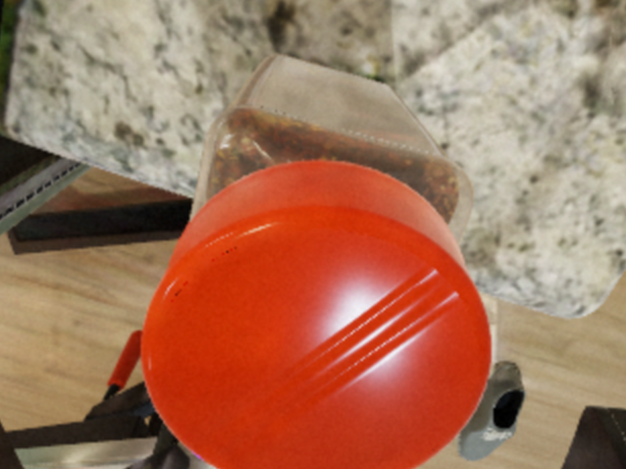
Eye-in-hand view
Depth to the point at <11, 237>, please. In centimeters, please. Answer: 104.6cm.
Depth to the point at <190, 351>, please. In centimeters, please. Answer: 8.2cm.
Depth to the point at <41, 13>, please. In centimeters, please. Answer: 20.0cm.
